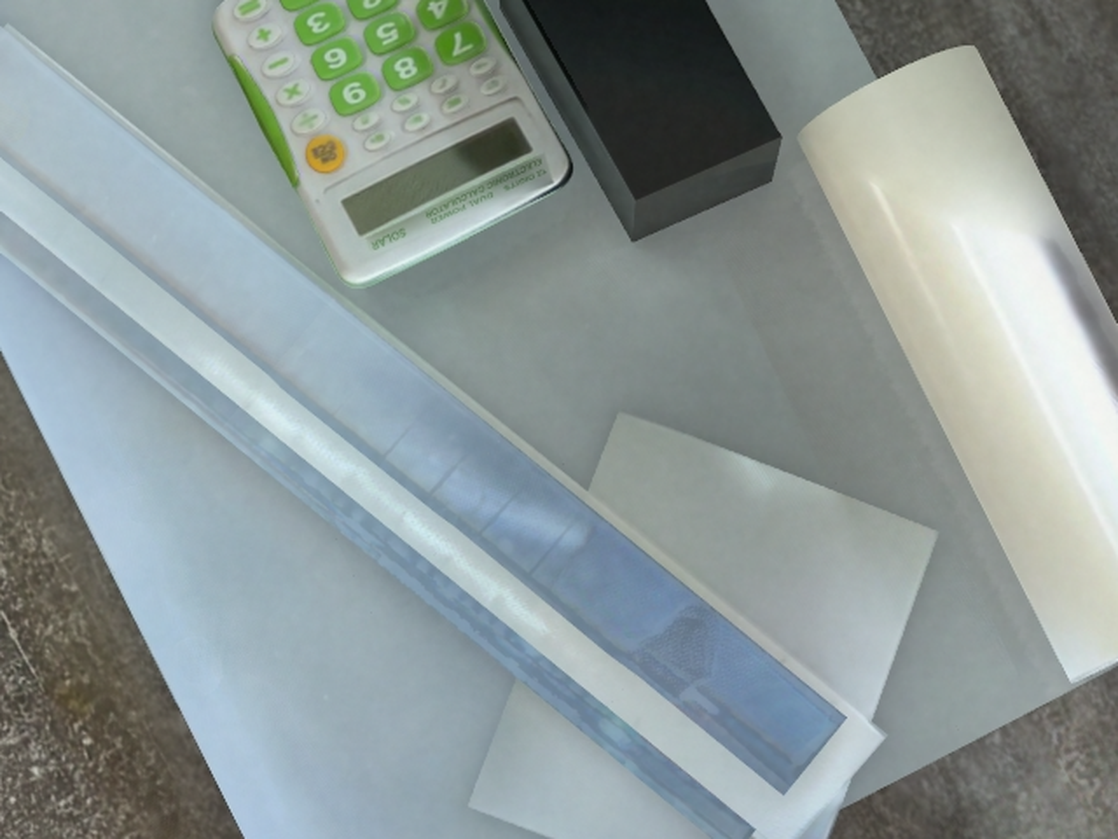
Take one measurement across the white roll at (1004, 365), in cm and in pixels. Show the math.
Real size ≈ 8.3 cm
Edge pixels: (931, 403), (1111, 312)
Apparent size = sqrt((1111 - 931)^2 + (403 - 312)^2) = 202 px
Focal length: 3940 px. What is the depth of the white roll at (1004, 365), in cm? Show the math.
Distance = focal length * real size / apparent size = 3940 * 8.3 / 202 = 161.9 cm
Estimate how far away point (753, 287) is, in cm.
168.8
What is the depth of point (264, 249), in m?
1.685
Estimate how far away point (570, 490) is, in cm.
167.0
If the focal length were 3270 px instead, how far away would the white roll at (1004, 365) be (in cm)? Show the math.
Distance = focal length * real size / apparent size = 3270 * 8.3 / 202 = 134.4 cm
